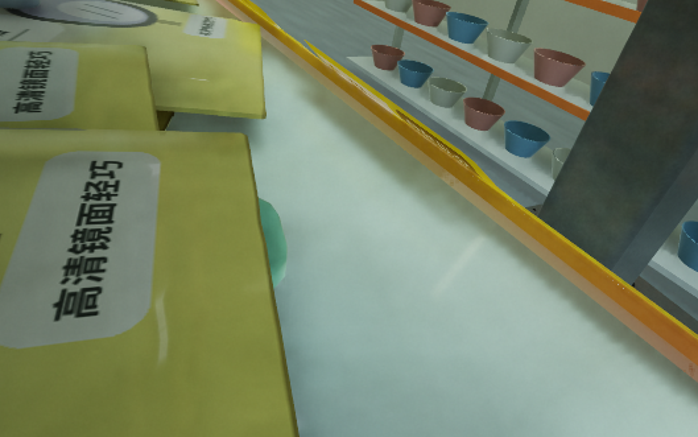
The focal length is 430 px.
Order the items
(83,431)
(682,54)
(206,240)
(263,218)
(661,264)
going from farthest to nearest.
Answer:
(661,264) > (682,54) > (263,218) > (206,240) > (83,431)

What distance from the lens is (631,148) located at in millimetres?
570

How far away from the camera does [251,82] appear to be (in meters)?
0.143

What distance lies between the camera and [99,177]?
0.211ft

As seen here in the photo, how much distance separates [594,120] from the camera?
61.0 centimetres

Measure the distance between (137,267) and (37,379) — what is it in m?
0.015

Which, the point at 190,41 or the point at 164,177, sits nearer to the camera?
the point at 164,177

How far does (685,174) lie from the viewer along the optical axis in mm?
546

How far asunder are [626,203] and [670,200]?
0.189 ft

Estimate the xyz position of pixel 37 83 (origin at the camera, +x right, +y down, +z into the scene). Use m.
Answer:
(-0.065, -0.028, 0.091)

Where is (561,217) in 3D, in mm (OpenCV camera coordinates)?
(348, -3, 687)

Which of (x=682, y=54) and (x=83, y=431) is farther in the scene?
(x=682, y=54)

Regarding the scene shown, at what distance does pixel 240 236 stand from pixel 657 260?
6.094ft

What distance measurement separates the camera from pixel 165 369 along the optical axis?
0.046 m

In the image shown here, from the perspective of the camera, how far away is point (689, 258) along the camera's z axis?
1500 mm

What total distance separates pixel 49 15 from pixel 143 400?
0.167 m

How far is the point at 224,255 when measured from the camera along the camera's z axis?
61 mm

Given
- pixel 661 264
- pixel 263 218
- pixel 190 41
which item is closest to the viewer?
pixel 263 218

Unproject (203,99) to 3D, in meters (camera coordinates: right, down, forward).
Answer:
(-0.043, -0.035, 0.127)

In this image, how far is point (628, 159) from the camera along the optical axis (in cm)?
57.6

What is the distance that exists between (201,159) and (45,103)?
0.128ft

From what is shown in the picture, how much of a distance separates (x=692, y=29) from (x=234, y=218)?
0.638 m

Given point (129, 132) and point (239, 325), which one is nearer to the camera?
point (239, 325)
